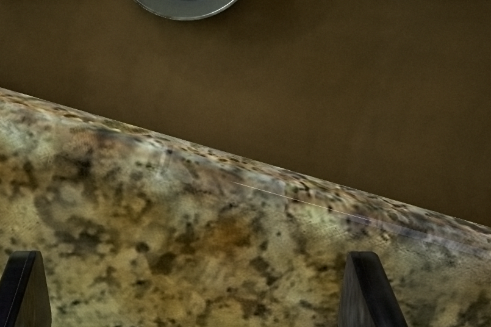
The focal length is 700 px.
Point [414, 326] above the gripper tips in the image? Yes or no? no
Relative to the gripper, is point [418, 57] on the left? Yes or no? no
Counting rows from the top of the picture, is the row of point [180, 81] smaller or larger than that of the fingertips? smaller
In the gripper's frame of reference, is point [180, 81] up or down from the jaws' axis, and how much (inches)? 1.1 in down
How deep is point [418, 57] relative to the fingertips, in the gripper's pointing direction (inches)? 8.6 in
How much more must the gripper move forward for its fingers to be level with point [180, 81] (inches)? 8.8 in
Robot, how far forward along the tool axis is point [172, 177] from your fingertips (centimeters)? 8.9 cm
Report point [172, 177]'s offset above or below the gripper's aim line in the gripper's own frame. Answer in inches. 0.8 in down
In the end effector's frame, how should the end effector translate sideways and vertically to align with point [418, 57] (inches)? 4.6 in to the right, 0.5 in down
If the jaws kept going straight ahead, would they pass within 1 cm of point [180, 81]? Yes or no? no
